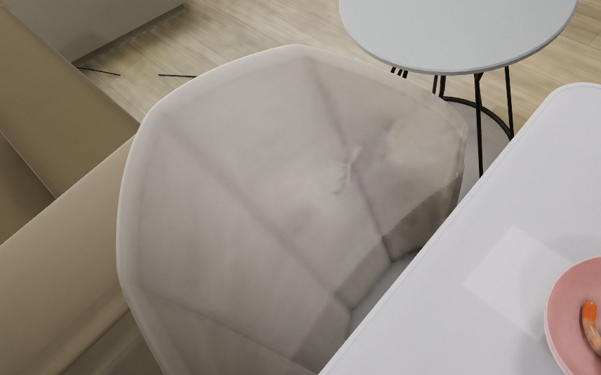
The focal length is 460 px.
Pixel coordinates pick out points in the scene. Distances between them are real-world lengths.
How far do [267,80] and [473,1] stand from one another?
59.2 cm

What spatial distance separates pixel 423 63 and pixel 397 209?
304 millimetres

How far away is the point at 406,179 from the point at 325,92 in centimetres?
19.4

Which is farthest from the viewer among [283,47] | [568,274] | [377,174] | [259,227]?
[377,174]

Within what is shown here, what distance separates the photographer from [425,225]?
74.3 cm

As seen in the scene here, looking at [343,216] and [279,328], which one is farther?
[343,216]

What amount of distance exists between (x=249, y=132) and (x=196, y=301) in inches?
7.54

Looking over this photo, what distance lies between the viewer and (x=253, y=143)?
0.528 meters

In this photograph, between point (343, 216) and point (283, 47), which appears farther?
point (343, 216)

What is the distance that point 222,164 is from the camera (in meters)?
0.517

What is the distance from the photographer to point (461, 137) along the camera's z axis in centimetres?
58.3

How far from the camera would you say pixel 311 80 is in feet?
1.721

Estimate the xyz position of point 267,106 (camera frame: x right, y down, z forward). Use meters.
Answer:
(-0.037, -0.090, 0.518)

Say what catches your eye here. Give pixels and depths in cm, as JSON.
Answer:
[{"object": "shrimp", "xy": [590, 329], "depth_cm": 40.6}]

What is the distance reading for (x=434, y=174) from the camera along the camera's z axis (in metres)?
0.646

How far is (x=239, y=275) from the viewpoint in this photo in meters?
0.527

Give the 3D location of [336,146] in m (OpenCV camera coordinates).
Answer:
(0.046, -0.052, 0.586)

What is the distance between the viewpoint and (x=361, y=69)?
1.743ft
